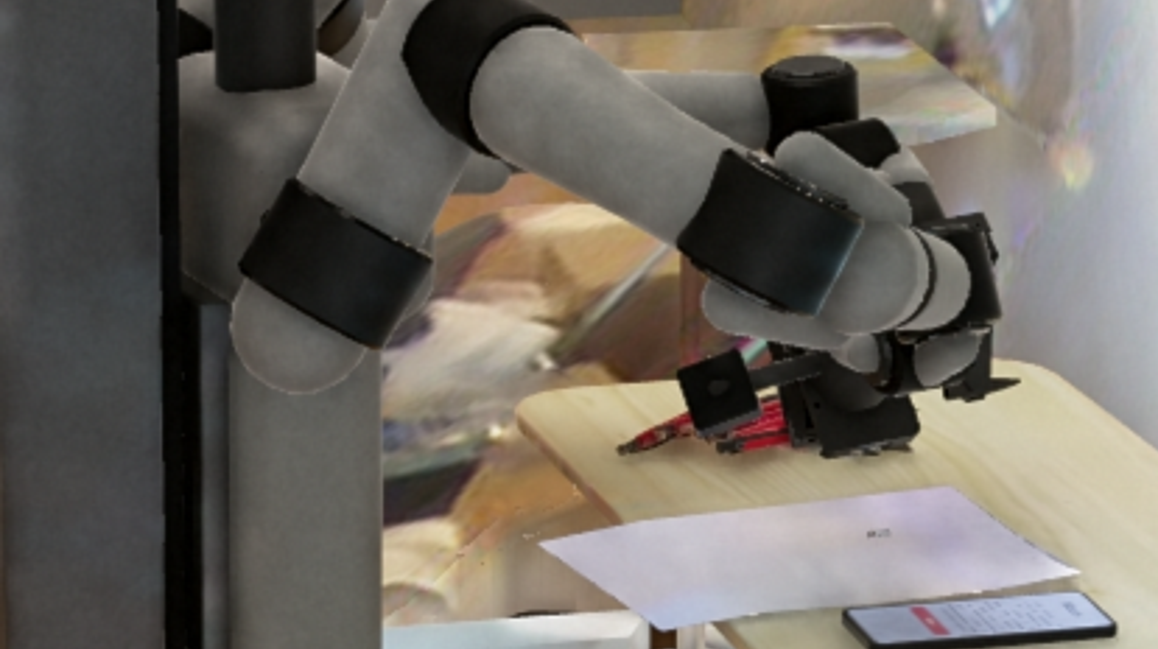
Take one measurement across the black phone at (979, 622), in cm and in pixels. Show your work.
True span ≈ 16.3 cm
Edges: (850, 633), (1107, 613)
Span in pixels = √((1107 − 850)² + (633 − 613)²) = 258 px
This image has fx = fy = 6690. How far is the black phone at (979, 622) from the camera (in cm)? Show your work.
Distance from the camera = focal length × true span / span in pixels = 6690 × 16.3 / 258 = 422.7 cm
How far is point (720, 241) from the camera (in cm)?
362.3
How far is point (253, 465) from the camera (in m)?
3.895
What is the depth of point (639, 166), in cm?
366.1
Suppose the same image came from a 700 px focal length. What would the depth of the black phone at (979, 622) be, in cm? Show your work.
Distance from the camera = focal length × true span / span in pixels = 700 × 16.3 / 258 = 44.2 cm
